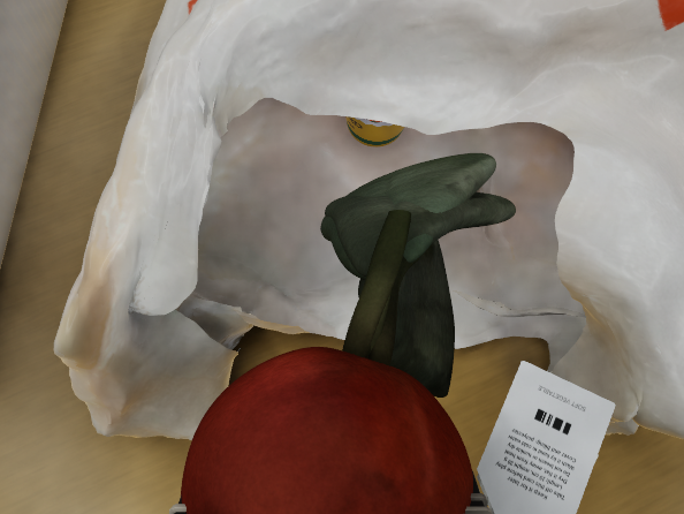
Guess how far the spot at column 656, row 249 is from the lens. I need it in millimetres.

around 277 millimetres

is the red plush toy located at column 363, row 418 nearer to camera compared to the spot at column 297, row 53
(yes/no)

yes

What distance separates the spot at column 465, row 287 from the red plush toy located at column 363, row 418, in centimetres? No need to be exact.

around 25 centimetres

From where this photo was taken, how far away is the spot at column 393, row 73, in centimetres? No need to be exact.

around 32 centimetres

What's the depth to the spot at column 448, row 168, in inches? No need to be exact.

around 9 inches

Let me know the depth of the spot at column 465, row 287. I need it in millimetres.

around 389 millimetres

